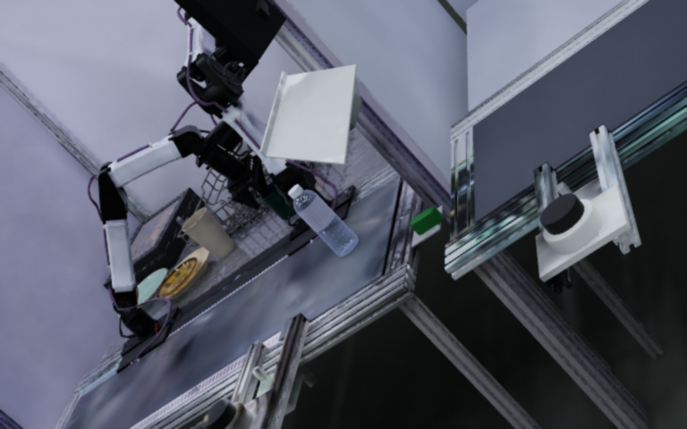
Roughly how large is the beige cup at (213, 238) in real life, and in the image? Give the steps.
Real size: about 14.7 cm
Opposite edges: (191, 216), (228, 253)
Size in the image = sqrt((228 - 191)^2 + (253 - 216)^2) = 52 px
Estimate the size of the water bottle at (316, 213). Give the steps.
Real size: about 18.4 cm
Opposite edges: (292, 187), (351, 250)
Size in the image = sqrt((351 - 292)^2 + (250 - 187)^2) = 86 px
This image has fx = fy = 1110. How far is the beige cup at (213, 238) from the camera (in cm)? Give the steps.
Depth = focal length * real size / size in the image = 1110 * 14.7 / 52 = 313.8 cm
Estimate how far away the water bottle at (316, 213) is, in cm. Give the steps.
Depth = focal length * real size / size in the image = 1110 * 18.4 / 86 = 237.5 cm
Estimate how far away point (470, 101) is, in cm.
252.8
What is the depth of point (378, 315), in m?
2.096
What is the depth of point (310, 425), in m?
3.696
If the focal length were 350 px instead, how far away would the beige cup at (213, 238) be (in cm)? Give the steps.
Depth = focal length * real size / size in the image = 350 * 14.7 / 52 = 98.9 cm
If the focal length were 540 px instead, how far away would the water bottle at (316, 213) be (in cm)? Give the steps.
Depth = focal length * real size / size in the image = 540 * 18.4 / 86 = 115.5 cm
